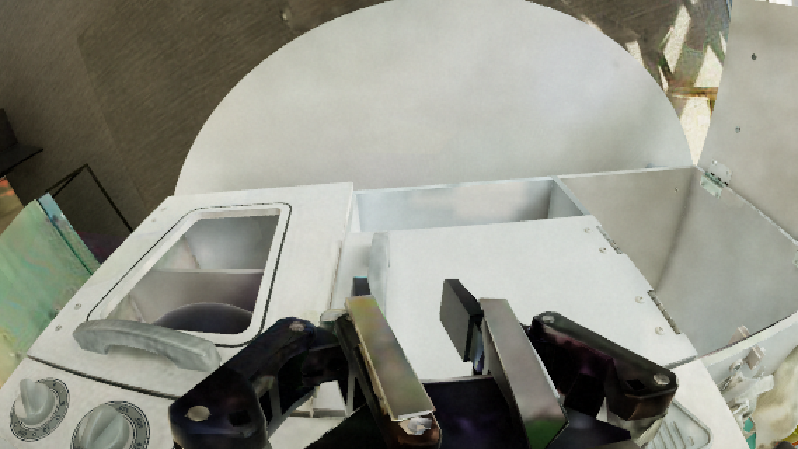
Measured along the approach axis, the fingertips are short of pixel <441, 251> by 5.1 inches.
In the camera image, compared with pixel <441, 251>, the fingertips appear lower.
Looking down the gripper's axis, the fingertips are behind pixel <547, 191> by 9.8 inches.
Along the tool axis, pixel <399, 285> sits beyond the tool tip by 3.8 inches.
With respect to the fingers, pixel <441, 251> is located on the right.
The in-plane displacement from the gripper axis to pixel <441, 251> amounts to 2.0 inches right and 0.9 inches down.
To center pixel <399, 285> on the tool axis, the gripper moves 0.4 inches right and 1.4 inches down.
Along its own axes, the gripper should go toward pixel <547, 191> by 8.5 inches right and 0.3 inches up.
